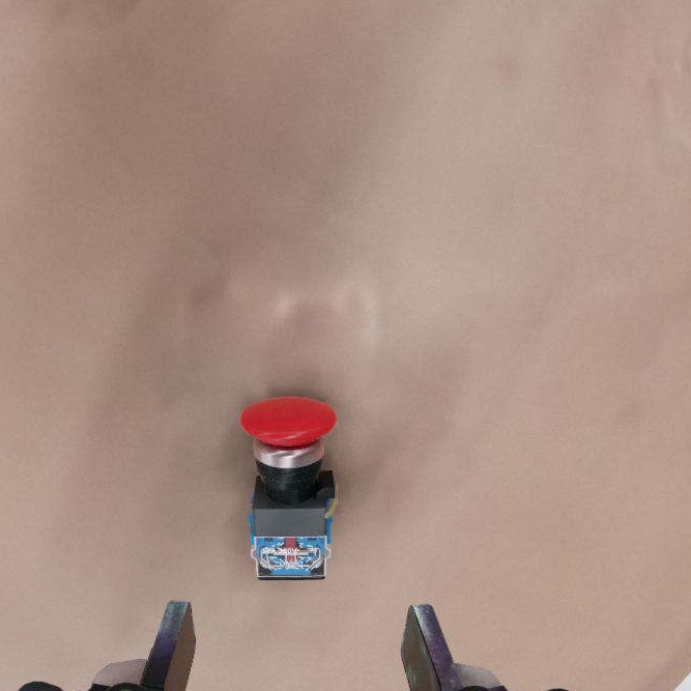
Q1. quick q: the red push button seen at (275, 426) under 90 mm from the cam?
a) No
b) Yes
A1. a

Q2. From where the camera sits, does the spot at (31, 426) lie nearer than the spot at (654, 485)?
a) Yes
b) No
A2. a

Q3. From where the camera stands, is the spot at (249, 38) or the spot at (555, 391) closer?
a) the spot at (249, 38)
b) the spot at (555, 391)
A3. a

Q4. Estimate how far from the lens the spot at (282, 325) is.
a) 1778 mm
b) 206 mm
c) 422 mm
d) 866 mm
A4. b

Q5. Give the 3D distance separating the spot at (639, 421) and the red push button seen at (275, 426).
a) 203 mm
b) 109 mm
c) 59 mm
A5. a

